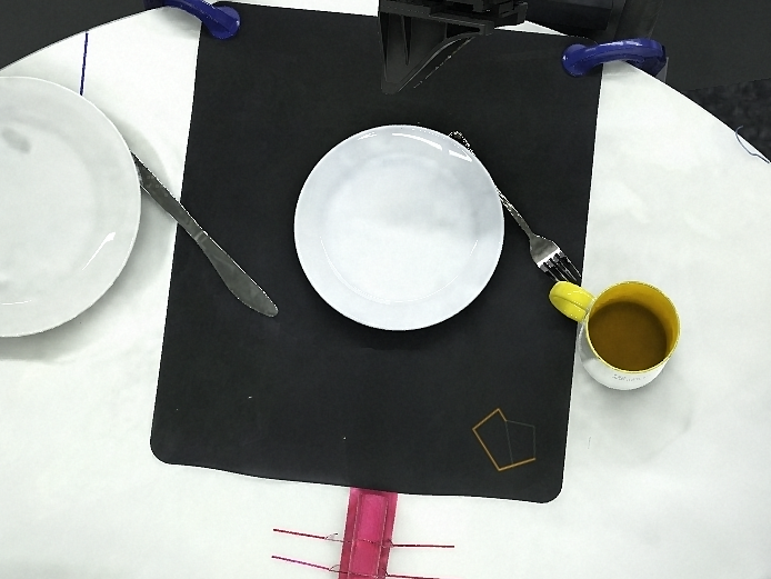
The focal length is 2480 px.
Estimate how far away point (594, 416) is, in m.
2.229
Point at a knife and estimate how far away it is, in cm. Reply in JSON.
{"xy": [218, 256], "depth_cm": 225.7}
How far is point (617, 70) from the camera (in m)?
2.283
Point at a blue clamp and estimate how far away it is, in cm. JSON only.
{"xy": [642, 55], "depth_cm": 228.8}
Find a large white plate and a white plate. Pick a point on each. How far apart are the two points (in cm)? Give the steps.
Large white plate: at (41, 253), depth ≈ 225.5 cm
White plate: at (400, 198), depth ≈ 225.8 cm
Difference in the image plane ≈ 33.0 cm
Depth difference = 225.8 - 225.5 = 0.3 cm
Straight-line distance = √(difference in the image plane² + depth difference²) = √(33.0² + 0.3²) = 33.0 cm
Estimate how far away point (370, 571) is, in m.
2.182
